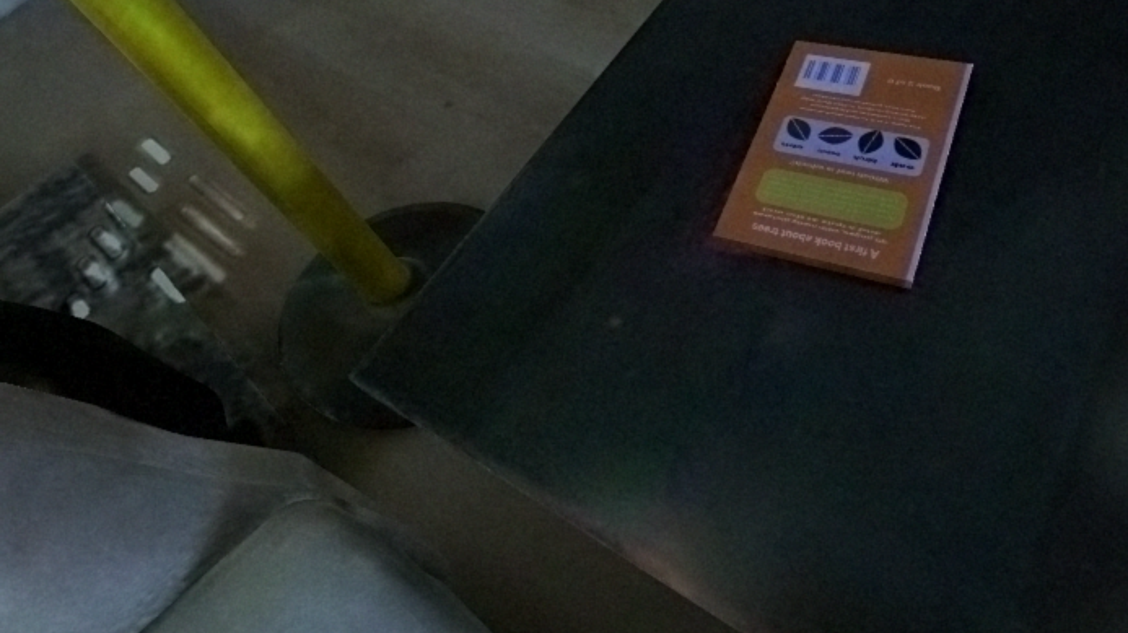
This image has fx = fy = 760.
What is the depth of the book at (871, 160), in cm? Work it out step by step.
True span ≈ 13.1 cm
Opposite edges: (757, 129), (940, 180)
Span in the image = √((940 - 757)² + (180 - 129)²) = 190 px
Depth = focal length · true span / span in the image = 760 · 13.1 / 190 = 52.4 cm
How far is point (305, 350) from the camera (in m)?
0.988
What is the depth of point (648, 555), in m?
0.418
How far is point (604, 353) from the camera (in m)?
0.488
